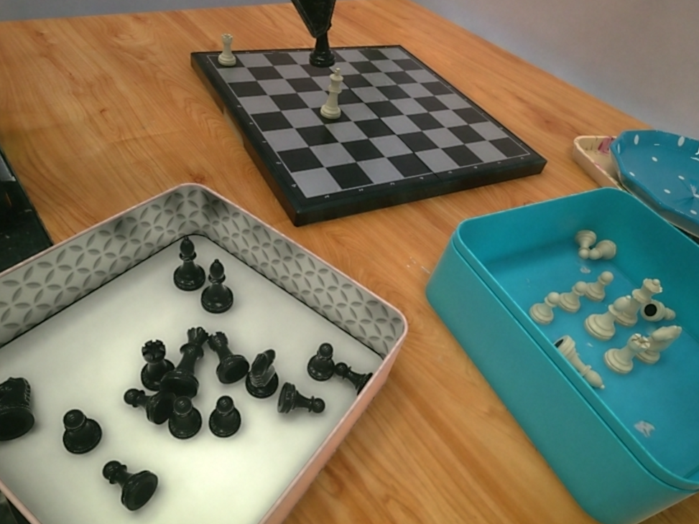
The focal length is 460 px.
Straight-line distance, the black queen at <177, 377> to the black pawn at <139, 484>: 0.050 m.
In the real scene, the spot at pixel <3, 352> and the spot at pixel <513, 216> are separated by 0.322 m, point to point.
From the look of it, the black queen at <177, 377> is 0.226 m from the camera.
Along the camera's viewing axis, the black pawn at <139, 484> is 0.193 m out.
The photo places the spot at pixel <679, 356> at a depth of 0.333 m.
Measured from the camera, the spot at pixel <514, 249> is 0.370 m away.
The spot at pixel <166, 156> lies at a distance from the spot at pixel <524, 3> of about 0.647 m.
